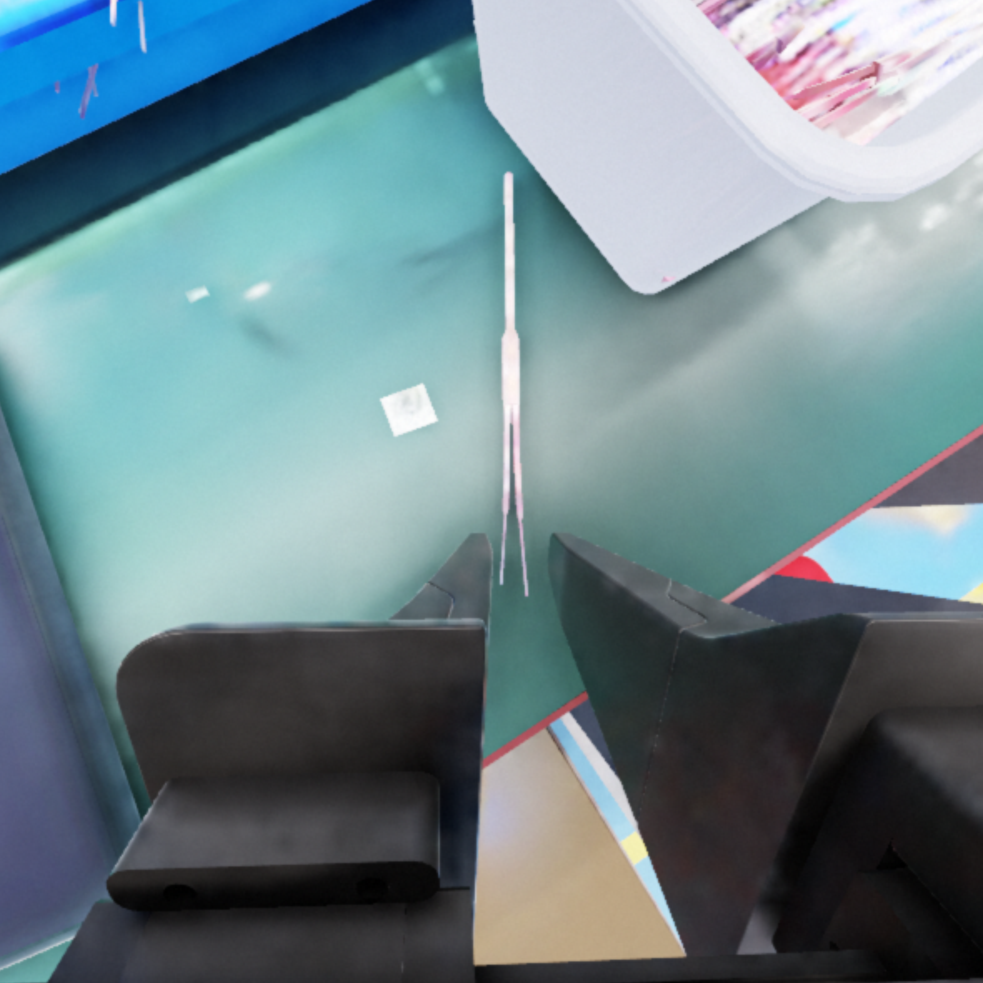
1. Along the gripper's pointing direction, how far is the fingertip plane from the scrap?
2.9cm
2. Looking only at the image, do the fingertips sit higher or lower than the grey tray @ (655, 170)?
lower
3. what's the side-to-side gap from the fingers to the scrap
left 2.6cm
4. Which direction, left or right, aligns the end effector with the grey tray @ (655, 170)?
right
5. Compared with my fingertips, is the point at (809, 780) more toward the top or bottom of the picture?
bottom
